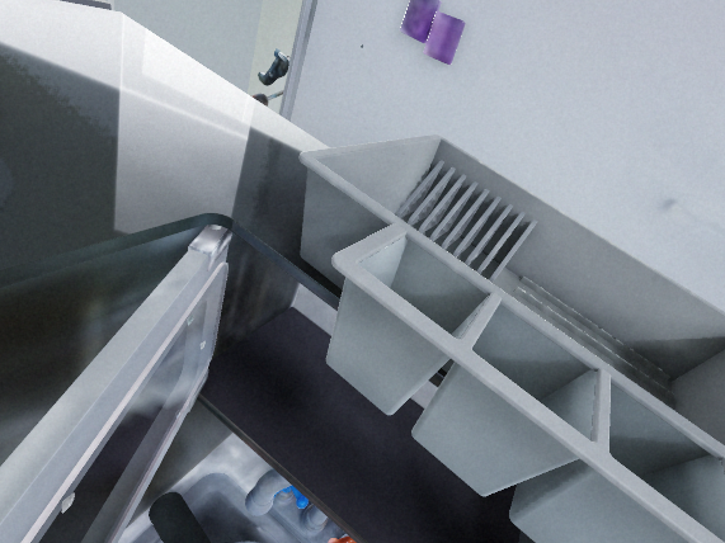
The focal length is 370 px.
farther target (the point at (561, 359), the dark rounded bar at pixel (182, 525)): dark rounded bar at pixel (182, 525)
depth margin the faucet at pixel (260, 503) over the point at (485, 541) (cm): 5
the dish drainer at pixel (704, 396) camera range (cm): 19
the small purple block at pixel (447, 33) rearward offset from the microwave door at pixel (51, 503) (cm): 36
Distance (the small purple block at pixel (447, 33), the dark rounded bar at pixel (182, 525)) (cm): 64
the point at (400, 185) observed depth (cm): 24
